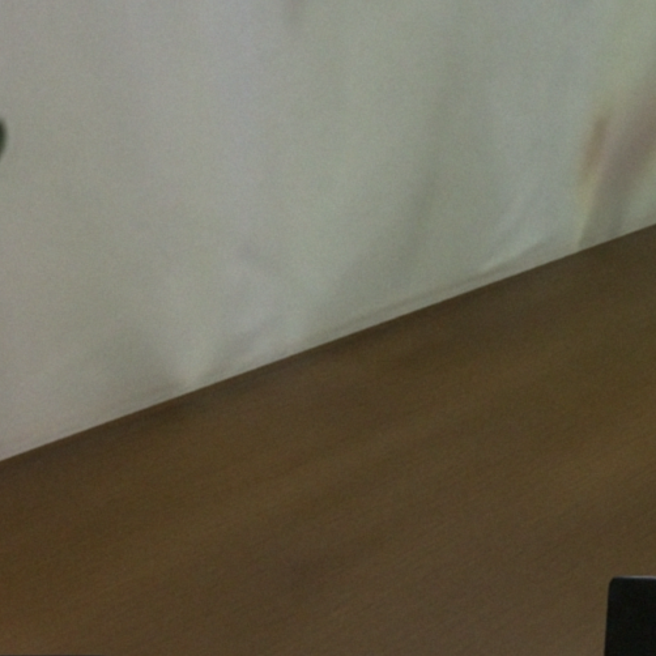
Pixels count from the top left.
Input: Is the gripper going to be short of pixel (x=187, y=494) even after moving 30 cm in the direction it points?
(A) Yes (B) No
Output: (B) No
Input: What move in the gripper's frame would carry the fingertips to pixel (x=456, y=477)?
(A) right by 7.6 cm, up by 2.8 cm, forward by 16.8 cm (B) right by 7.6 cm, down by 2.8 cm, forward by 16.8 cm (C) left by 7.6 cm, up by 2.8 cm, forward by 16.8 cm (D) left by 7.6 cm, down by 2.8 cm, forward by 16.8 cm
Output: (B) right by 7.6 cm, down by 2.8 cm, forward by 16.8 cm
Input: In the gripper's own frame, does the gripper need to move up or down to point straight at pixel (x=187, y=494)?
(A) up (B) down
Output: (B) down
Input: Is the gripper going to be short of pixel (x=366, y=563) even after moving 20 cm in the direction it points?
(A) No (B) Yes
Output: (A) No
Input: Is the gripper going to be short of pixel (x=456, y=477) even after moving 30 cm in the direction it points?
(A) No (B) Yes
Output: (A) No
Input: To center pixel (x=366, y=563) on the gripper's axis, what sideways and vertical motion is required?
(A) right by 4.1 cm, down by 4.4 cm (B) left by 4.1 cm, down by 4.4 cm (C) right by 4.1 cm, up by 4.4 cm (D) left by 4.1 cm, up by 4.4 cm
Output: (A) right by 4.1 cm, down by 4.4 cm
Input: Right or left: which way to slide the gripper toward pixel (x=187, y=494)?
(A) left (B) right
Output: (A) left
